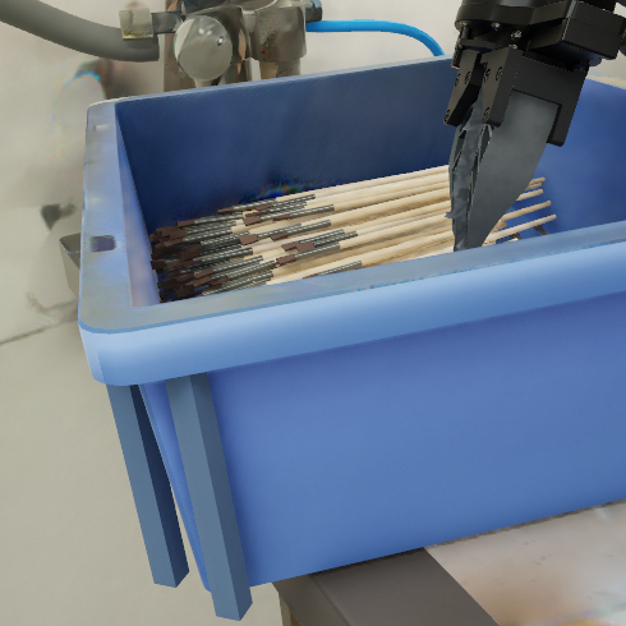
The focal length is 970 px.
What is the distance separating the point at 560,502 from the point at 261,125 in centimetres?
39.5

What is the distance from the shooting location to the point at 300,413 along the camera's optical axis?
338 millimetres

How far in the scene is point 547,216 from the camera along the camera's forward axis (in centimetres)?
67.7

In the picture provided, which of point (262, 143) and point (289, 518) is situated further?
point (262, 143)

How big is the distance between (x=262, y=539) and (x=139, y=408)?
0.068 meters

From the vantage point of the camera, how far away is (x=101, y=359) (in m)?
0.304

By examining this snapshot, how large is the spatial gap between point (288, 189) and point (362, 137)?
6.6 cm

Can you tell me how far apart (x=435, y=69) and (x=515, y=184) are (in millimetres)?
305

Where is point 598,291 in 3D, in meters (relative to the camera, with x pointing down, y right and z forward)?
(-0.007, 0.097, 0.328)

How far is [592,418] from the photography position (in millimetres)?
369

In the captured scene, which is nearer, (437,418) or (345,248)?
(437,418)

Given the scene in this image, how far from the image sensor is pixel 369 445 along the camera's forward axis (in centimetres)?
35.1

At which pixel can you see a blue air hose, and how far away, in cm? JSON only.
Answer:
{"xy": [390, 27], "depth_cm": 81.9}

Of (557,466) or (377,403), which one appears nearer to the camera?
(377,403)

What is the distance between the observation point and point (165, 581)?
372 millimetres

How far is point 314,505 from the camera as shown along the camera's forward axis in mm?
357

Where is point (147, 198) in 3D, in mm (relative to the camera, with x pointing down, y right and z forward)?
(-81, -117, 689)

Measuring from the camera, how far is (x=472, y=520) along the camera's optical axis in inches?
14.86
